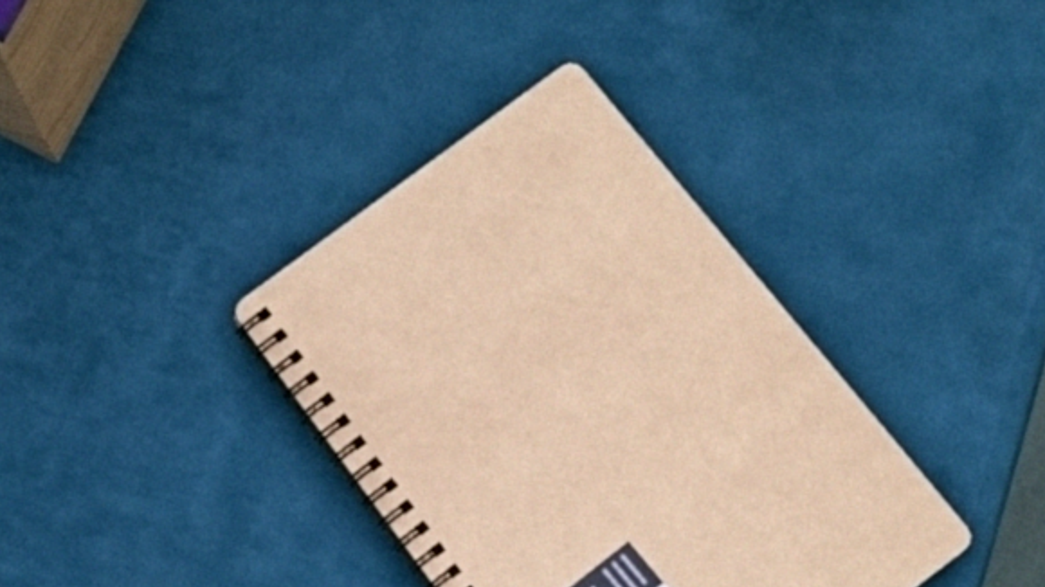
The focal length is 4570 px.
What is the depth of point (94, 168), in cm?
151.7
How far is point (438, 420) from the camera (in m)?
1.506
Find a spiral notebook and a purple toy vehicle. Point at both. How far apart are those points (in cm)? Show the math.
Spiral notebook: pixel (572, 436), depth ~ 151.0 cm
Purple toy vehicle: pixel (29, 62), depth ~ 144.6 cm
Difference in the image plane ~ 20.7 cm
Depth difference = 151.0 - 144.6 = 6.4 cm
Straight-line distance = sqrt(difference in the image plane**2 + depth difference**2) = sqrt(20.7**2 + 6.4**2) = 21.7 cm
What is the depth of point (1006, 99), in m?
1.554
